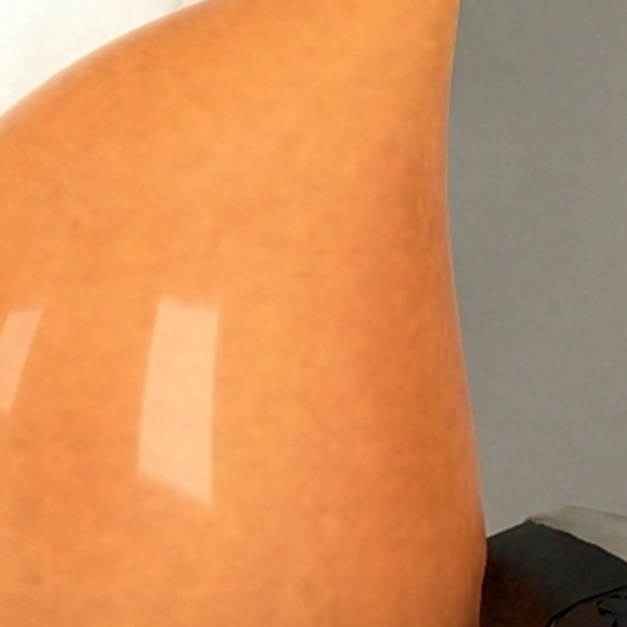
### From the camera, how far is the surface at (405,490)?
A: 9 cm
B: 5 cm
C: 3 cm
A: 9 cm

### Guess how far the orange mango seen at (127,622) is from the lens.
A: 2 cm
B: 1 cm
C: 8 cm
D: 4 cm
C: 8 cm

### What's the depth of the surface at (148,253) in this frame?
A: 12 cm
B: 8 cm
B: 8 cm

### Which lies at the greater depth: the surface at (565,319) or the surface at (222,422)?
A: the surface at (222,422)
B: the surface at (565,319)
B: the surface at (565,319)

